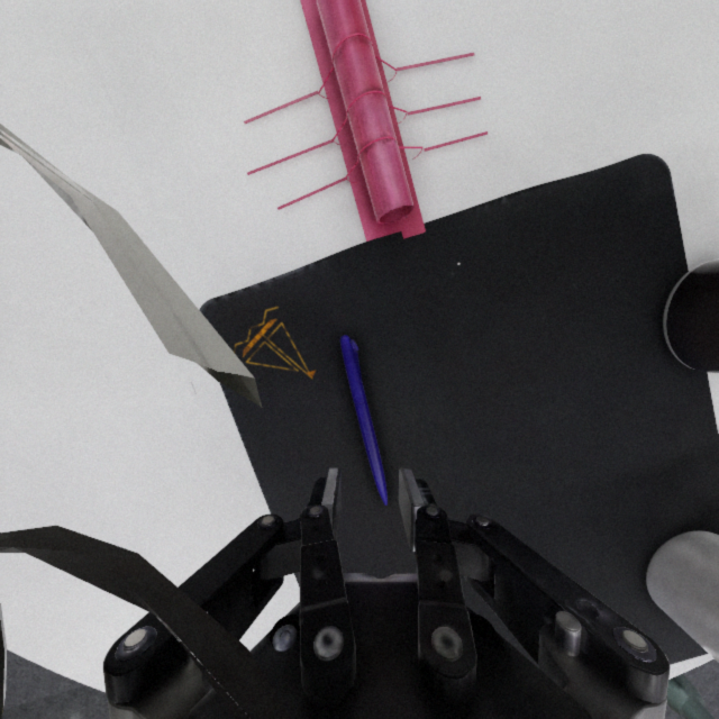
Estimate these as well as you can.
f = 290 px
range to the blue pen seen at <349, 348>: 21.6 centimeters.
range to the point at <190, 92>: 20.5 centimeters.
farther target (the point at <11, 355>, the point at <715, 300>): The point at <11, 355>.
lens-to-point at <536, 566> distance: 9.2 centimeters.
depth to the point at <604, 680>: 6.8 centimeters.
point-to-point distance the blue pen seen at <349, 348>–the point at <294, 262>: 7.8 centimeters.
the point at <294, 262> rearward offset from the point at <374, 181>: 3.0 centimeters.
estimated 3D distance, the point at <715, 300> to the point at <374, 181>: 23.9 centimeters.
